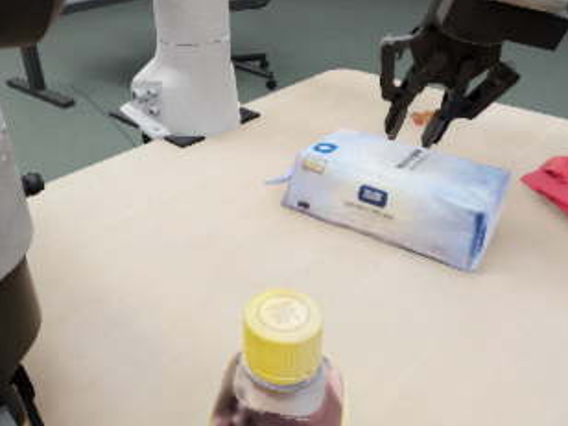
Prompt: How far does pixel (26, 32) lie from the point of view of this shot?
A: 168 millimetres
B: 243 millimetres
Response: B

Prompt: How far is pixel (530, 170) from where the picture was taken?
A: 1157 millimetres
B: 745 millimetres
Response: B

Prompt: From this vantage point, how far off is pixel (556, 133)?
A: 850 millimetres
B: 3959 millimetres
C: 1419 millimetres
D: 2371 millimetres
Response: A

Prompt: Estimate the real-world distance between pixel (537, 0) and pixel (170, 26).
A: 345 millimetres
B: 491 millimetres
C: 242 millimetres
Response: B

